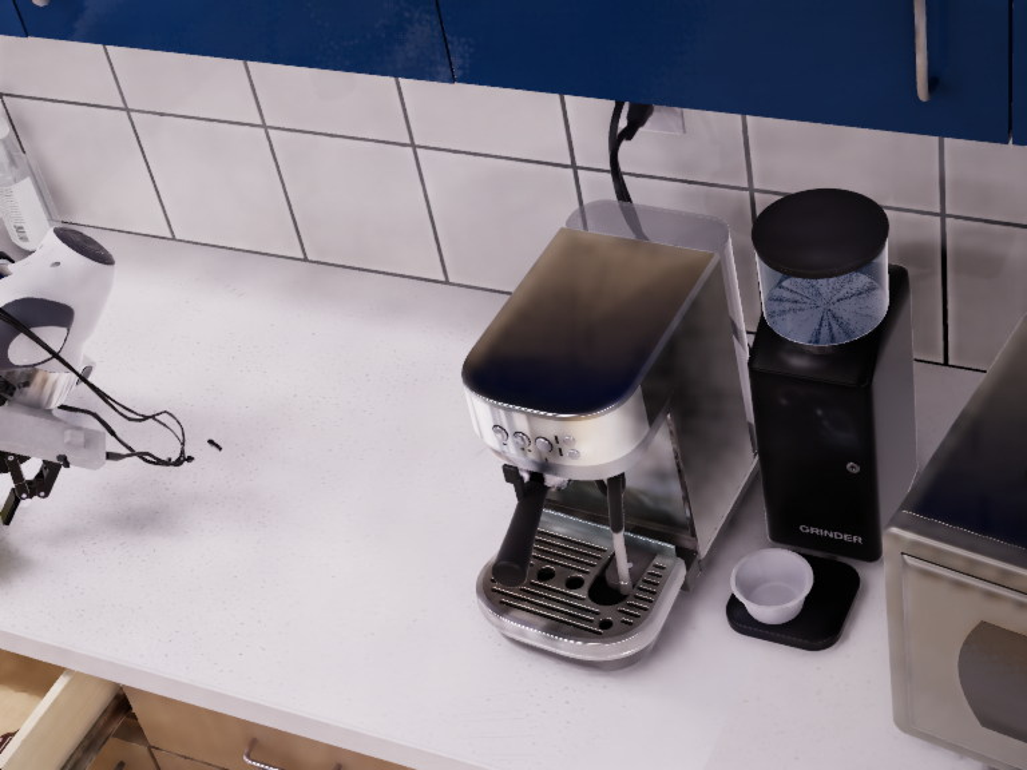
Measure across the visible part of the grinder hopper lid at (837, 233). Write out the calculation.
True size ≈ 11.9 cm
Edges: (751, 233), (889, 233)
Apparent size = 889 − 751 = 138 px
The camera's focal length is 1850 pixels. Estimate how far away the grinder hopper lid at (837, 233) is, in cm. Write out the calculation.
Distance = focal length × true size / apparent size = 1850 × 11.9 / 138 = 159.5 cm
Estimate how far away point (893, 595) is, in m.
1.50
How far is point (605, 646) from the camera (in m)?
1.70
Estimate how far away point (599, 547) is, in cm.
180.2
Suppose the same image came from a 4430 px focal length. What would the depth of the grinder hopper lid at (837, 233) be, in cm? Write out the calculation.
Distance = focal length × true size / apparent size = 4430 × 11.9 / 138 = 382.0 cm
